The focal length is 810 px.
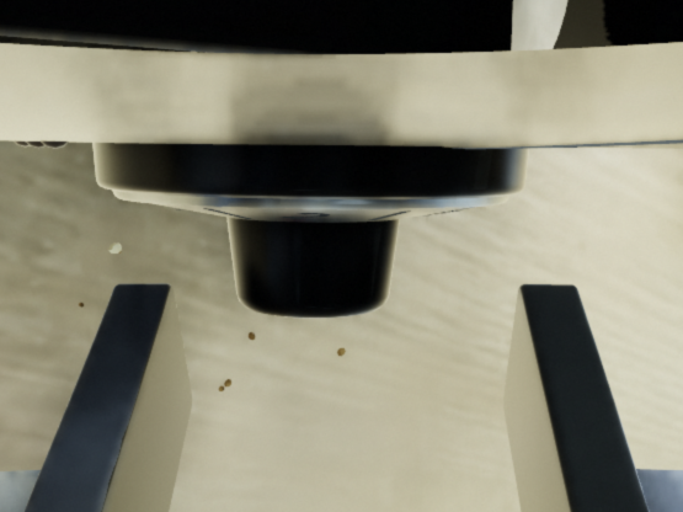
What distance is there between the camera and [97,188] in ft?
0.445

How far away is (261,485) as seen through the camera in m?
0.156

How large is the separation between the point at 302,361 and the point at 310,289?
0.067 meters

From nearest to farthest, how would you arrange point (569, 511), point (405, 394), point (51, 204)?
point (569, 511), point (51, 204), point (405, 394)

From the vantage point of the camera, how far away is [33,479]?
77mm

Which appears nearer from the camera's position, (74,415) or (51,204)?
(74,415)

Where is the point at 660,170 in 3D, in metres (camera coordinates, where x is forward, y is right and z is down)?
(0.197, 0.078, -0.021)

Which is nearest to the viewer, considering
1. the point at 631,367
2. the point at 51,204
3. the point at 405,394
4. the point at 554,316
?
the point at 554,316

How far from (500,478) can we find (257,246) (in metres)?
0.114

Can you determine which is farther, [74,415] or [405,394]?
[405,394]

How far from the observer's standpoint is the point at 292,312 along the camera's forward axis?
0.306ft

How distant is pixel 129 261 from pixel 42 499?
71mm

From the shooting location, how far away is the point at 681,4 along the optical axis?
138 mm

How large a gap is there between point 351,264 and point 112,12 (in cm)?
5.8

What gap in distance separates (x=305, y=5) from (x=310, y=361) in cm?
6.6

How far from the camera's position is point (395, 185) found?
0.076 m

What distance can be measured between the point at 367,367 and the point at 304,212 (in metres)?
0.087

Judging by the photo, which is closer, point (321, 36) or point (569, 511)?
point (569, 511)

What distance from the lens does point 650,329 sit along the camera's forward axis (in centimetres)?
20.1

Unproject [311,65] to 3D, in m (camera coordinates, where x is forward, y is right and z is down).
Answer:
(0.019, -0.001, -0.004)

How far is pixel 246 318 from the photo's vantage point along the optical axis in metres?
0.150

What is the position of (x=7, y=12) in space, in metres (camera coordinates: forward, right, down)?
(0.114, -0.046, -0.034)

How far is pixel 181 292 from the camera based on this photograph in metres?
0.144
